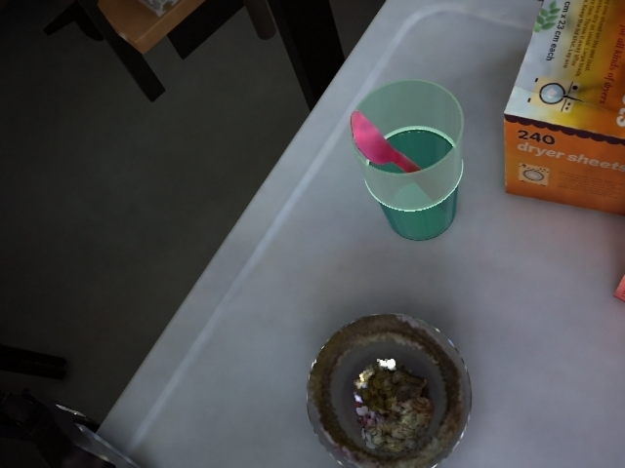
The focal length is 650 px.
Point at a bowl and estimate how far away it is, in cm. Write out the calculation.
Location: (452, 383)
Opposite edges: (306, 390), (471, 390)
Size in pixels = 471 - 306 = 165 px
Actual size ≈ 12.5 cm
Distance from the camera = focal length · actual size / size in pixels = 650 · 12.5 / 165 = 49.2 cm
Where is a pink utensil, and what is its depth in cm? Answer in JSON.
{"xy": [379, 150], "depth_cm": 52.5}
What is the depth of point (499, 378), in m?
0.53
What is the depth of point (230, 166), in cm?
181.8
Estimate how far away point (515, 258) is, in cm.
57.0
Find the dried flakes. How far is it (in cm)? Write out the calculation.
Location: (394, 441)
Opposite edges: (368, 437), (403, 437)
Size in pixels = 403 - 368 = 35 px
Actual size ≈ 2.8 cm
Distance from the camera = focal length · actual size / size in pixels = 650 · 2.8 / 35 = 52.0 cm
